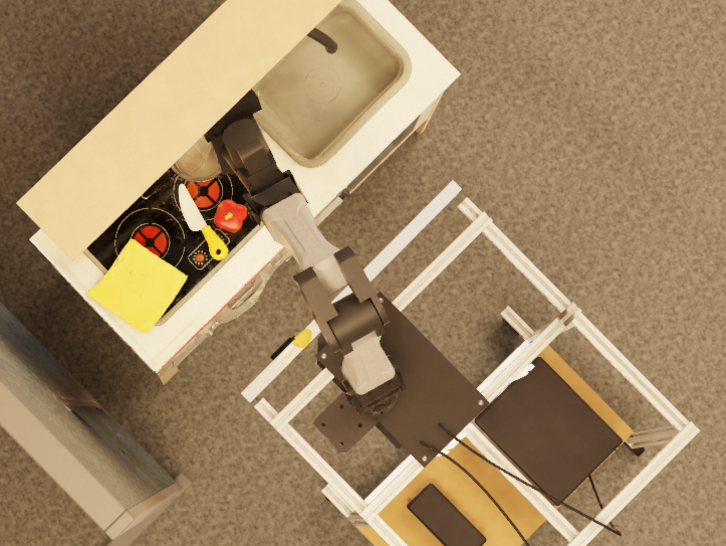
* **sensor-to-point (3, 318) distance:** 4.95 m.
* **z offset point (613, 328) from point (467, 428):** 0.71 m.
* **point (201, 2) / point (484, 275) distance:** 0.70 m.
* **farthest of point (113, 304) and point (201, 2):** Point (201, 2).
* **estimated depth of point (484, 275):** 5.21 m.
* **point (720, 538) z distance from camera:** 5.19 m.
